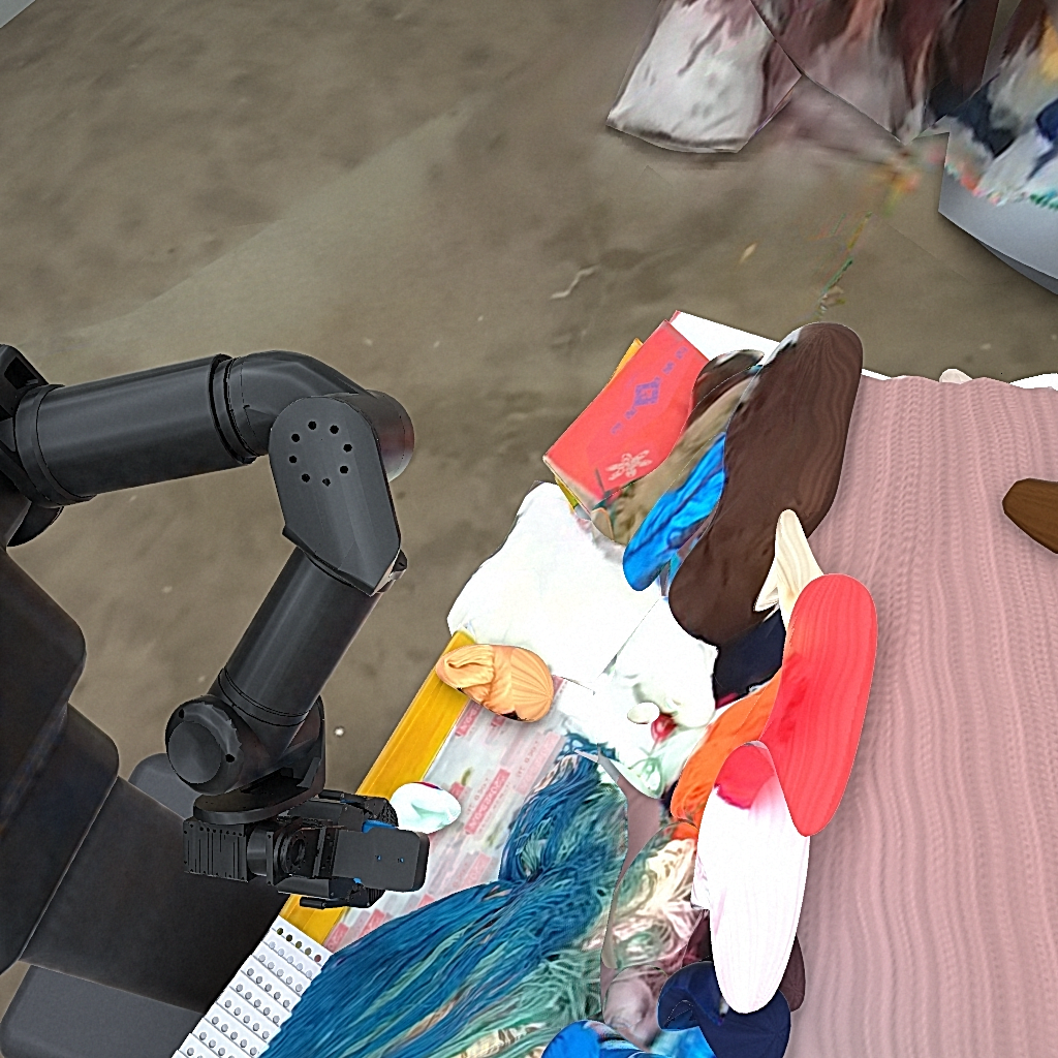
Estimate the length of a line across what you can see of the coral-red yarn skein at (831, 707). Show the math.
True size ≈ 8.2 cm
Edges: (777, 693), (864, 716)
Apparent size = sqrt((864 - 777)^2 + (716 - 693)^2) = 90 px
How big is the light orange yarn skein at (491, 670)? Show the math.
True size ≈ 13.9 cm
Edges: (451, 651), (552, 701)
Apparent size = sqrt((552 - 451)^2 + (701 - 651)^2) = 113 px
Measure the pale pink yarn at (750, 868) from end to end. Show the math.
True size ≈ 21.6 cm
Edges: (732, 1009), (766, 747)
Apparent size = sqrt((766 - 732)^2 + (1009 - 747)^2) = 264 px
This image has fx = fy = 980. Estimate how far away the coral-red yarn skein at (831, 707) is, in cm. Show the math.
Depth = focal length * true size / apparent size = 980 * 8.2 / 90 = 89.3 cm
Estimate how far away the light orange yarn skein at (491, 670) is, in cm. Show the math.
Depth = focal length * true size / apparent size = 980 * 13.9 / 113 = 120.5 cm
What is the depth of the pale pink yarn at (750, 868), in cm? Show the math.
Depth = focal length * true size / apparent size = 980 * 21.6 / 264 = 80.2 cm
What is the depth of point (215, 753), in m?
0.725
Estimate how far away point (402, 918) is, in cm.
104.2
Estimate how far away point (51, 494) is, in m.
0.730
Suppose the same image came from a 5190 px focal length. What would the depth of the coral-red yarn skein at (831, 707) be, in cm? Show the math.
Depth = focal length * true size / apparent size = 5190 * 8.2 / 90 = 472.9 cm
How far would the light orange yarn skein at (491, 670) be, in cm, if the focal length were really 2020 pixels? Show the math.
Depth = focal length * true size / apparent size = 2020 * 13.9 / 113 = 248.5 cm
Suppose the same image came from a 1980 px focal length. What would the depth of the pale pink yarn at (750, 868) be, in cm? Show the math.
Depth = focal length * true size / apparent size = 1980 * 21.6 / 264 = 162.0 cm
